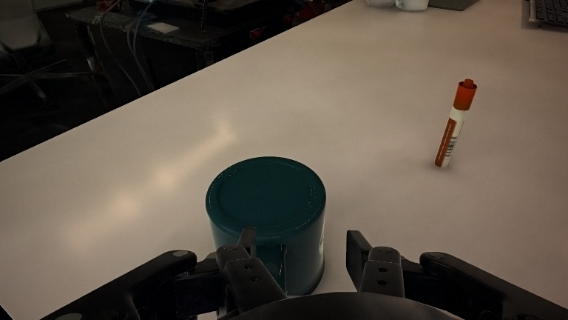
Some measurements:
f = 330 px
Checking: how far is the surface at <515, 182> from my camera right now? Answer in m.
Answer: 0.405 meters
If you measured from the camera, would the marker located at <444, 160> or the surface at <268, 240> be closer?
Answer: the surface at <268, 240>
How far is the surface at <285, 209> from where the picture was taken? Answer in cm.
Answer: 25.1 centimeters
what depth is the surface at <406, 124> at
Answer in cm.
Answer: 52.0 centimeters
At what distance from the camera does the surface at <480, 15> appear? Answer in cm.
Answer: 104.1 centimeters
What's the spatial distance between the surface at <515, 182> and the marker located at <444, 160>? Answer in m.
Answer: 0.087 meters
